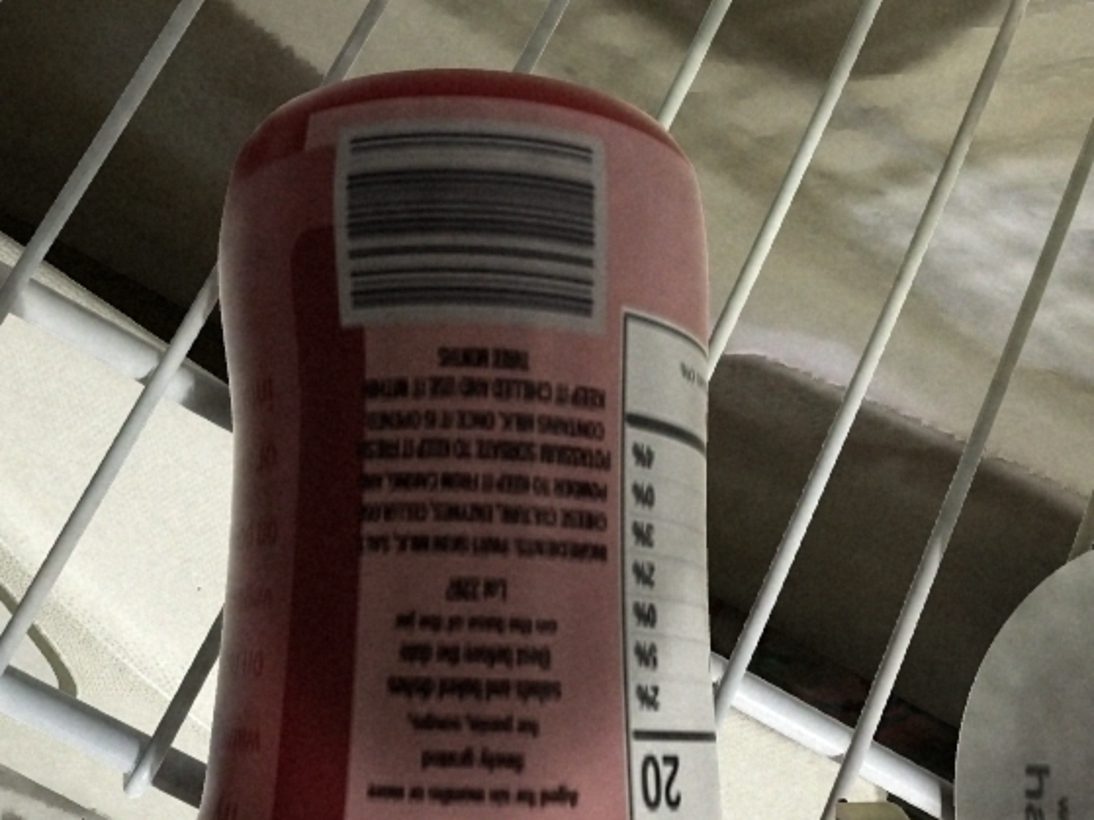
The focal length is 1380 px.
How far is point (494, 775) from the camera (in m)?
0.140
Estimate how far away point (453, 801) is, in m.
0.139
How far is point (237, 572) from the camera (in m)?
0.163
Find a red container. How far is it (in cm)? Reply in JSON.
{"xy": [429, 453], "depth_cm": 14.8}
